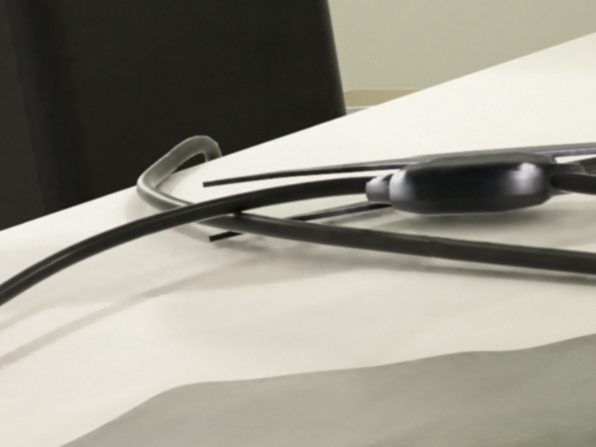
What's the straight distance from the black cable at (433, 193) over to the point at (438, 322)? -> 0.073 m.
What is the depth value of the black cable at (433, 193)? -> 0.542 m.
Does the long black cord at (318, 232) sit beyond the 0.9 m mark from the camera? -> Nope.
